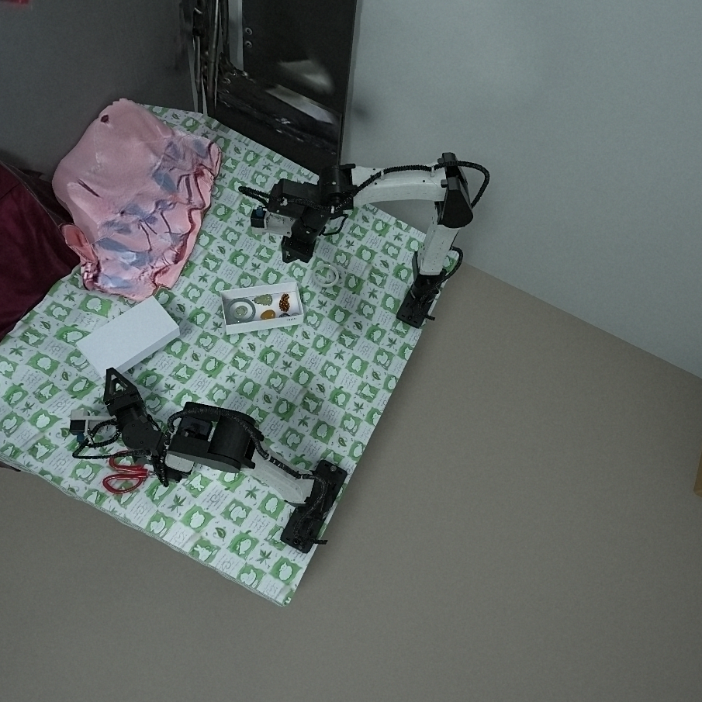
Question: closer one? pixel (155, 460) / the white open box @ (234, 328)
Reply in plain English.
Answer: Pixel (155, 460) is nearer the lens.

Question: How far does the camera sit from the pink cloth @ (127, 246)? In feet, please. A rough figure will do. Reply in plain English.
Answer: About 5ft from the camera.

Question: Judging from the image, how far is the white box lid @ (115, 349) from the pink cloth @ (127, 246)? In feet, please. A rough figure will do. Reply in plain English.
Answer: 1ft or so.

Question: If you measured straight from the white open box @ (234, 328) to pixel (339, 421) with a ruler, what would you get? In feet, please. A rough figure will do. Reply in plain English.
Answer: ~1ft

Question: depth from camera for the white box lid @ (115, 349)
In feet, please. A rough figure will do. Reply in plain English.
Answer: It's 4ft away.

